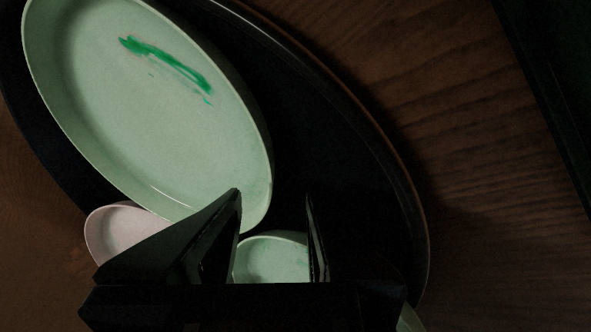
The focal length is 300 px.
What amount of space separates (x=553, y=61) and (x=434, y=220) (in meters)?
0.10

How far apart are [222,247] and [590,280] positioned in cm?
19.4

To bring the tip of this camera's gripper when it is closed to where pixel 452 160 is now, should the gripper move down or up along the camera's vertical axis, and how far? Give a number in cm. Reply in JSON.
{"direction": "up", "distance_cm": 2.1}

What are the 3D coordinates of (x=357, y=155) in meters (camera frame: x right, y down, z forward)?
(0.034, -0.006, 0.163)

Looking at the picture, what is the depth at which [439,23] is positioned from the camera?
113 millimetres

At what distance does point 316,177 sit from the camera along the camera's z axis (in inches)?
7.35

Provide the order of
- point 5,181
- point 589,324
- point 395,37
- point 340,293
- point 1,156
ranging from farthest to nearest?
point 5,181, point 1,156, point 589,324, point 395,37, point 340,293

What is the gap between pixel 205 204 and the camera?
0.838ft

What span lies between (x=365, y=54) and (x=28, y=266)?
909 mm

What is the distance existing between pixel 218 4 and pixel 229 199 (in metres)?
0.08

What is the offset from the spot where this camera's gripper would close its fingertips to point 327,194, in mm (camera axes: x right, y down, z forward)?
(32, 1, 35)

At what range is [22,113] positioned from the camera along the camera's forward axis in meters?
0.25

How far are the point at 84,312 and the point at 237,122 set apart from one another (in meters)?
0.12

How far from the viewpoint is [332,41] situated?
0.437 feet

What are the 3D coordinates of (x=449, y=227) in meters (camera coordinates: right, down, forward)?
(0.090, 0.036, 0.173)

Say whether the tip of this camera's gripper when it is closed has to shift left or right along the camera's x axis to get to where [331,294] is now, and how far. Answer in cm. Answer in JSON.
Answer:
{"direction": "right", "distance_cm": 2.0}

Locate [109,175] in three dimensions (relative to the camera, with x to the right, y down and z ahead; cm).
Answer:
(-16.1, 0.8, 25.6)

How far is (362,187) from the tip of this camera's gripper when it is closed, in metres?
0.06

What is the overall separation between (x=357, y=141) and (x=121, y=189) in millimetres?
213

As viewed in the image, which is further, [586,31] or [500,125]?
[500,125]

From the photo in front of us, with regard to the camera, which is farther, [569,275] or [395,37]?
[569,275]

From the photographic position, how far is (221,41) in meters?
0.15

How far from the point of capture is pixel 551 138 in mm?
123

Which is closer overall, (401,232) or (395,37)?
(395,37)

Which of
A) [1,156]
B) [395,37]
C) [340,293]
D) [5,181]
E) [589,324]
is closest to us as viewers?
[340,293]

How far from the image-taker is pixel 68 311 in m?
0.72

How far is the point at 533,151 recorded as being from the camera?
12.9 cm
